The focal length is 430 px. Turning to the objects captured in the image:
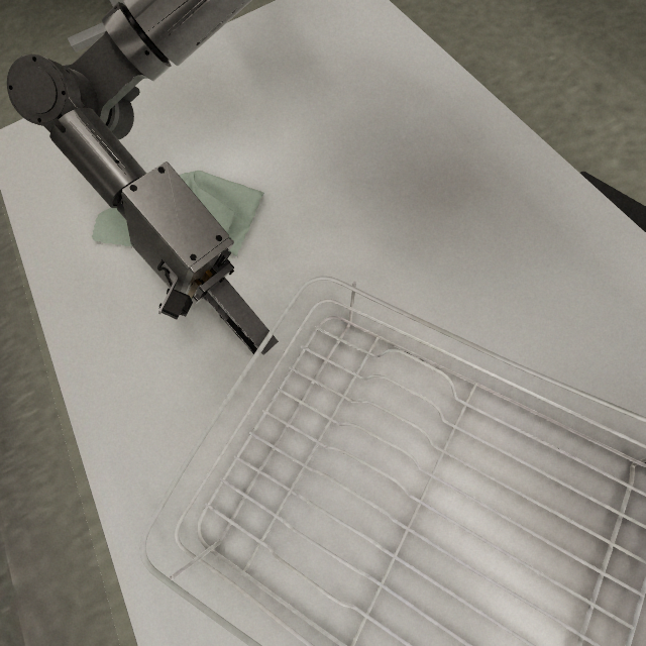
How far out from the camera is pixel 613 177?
4.689 ft

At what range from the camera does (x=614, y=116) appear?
5.001ft

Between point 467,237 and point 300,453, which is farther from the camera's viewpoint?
point 467,237

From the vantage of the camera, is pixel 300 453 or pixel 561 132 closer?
pixel 300 453

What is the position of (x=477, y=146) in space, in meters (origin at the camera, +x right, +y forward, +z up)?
(0.213, 0.587, 0.242)

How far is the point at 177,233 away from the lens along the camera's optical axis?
1.116 ft

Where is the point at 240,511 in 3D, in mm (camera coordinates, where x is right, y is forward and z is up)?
(-85, 440, -194)

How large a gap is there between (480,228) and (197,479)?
1.463 ft

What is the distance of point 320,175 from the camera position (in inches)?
23.51

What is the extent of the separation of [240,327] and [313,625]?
27.2 cm

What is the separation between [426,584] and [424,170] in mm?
489

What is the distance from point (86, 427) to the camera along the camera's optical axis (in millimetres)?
492

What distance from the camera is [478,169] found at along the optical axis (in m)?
0.57

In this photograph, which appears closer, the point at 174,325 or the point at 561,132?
the point at 174,325

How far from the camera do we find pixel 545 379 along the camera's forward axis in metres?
0.37

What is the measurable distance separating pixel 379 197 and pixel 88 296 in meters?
0.41

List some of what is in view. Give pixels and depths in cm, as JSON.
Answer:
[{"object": "white wire dish rack", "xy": [612, 406], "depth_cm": 35.7}]

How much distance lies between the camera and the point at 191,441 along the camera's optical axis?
0.47 m
